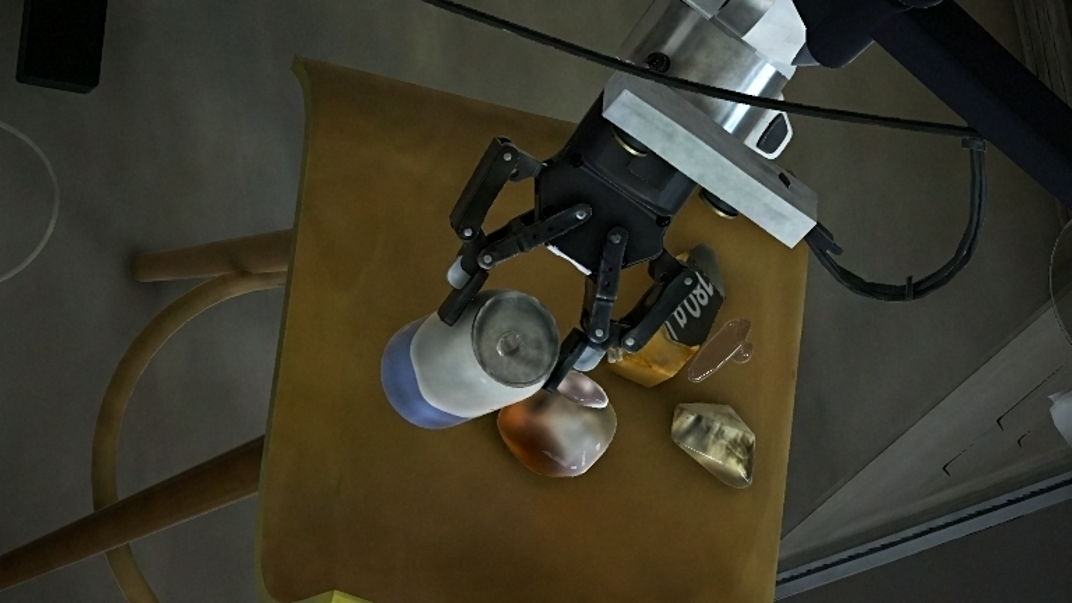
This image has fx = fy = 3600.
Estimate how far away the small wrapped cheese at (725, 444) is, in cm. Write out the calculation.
Physical size ≈ 6.3 cm
Opposite edges: (678, 404), (753, 467)
Apparent size = √((753 − 678)² + (467 − 404)²) = 98 px
Distance = focal length × physical size ÷ apparent size = 3600 × 6.3 ÷ 98 = 231.4 cm
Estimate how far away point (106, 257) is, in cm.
276.3
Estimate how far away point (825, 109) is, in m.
1.52
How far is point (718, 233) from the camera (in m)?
2.31
